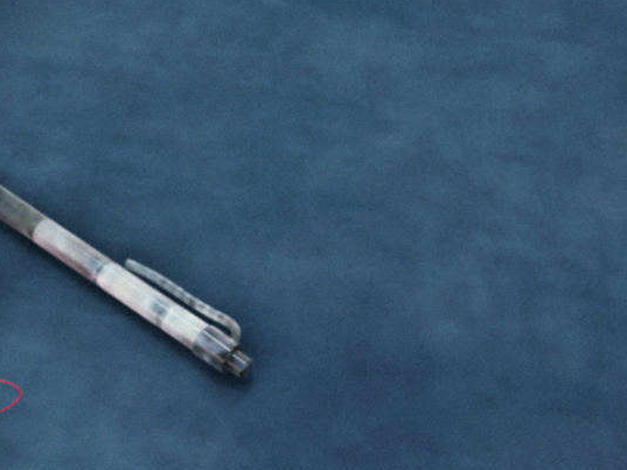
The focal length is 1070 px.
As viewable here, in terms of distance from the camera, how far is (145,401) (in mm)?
321

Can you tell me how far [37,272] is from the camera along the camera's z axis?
1.144 feet

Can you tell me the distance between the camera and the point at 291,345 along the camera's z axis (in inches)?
13.32

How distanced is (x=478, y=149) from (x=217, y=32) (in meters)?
0.12

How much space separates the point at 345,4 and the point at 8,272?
185 millimetres

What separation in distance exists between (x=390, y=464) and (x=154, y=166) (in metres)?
0.14

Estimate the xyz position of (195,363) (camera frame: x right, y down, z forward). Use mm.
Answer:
(-37, 40, 331)

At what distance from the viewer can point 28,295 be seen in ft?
1.12

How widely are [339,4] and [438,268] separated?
13.9cm

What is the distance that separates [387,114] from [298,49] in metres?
0.05

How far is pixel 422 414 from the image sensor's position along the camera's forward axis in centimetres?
32.6

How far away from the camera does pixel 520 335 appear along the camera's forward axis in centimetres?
34.8

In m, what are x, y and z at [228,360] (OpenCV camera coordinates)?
(-0.026, 0.038, 0.324)

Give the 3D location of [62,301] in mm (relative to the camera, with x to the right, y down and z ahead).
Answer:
(-81, 21, 342)

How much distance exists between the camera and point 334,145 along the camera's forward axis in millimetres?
396

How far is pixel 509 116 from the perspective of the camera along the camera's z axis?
412mm

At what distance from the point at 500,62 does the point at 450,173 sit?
0.213 ft

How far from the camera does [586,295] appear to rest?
360 mm
